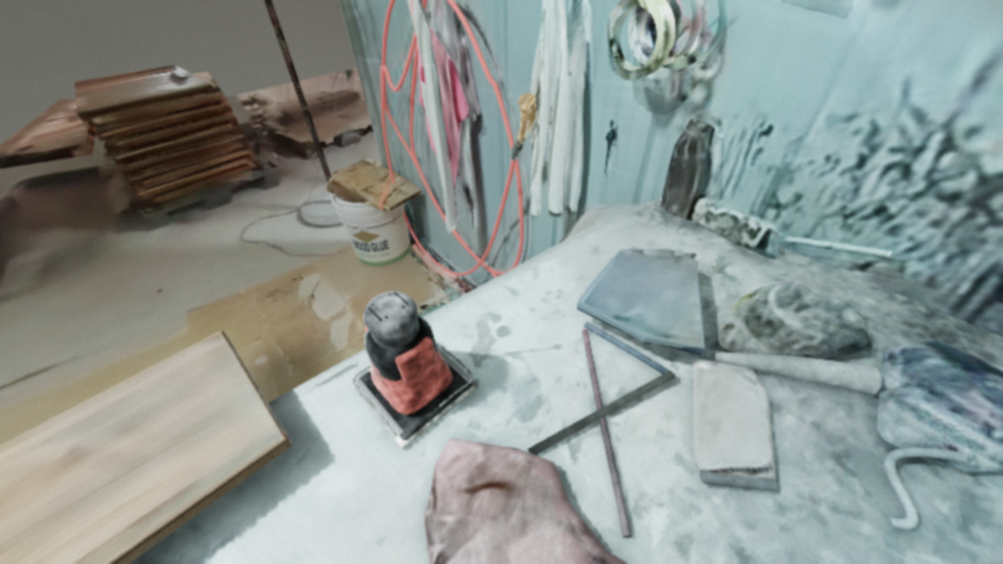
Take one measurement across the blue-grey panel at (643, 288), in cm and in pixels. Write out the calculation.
Actual size ~ 13.0 cm
Edge pixels: (602, 270), (702, 315)
Apparent size = sqrt((702 - 602)**2 + (315 - 270)**2) = 110 px
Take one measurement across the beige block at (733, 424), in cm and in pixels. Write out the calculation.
Actual size ~ 7.6 cm
Edge pixels: (693, 424), (771, 424)
Apparent size = 771 - 693 = 78 px
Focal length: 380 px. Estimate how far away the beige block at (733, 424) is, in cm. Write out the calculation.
Distance from the camera = focal length * actual size / apparent size = 380 * 7.6 / 78 = 37.0 cm
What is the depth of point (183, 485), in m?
0.323
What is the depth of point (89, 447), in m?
0.347
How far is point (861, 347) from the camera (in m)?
0.439
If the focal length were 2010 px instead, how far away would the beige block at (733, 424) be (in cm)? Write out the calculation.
Distance from the camera = focal length * actual size / apparent size = 2010 * 7.6 / 78 = 195.8 cm
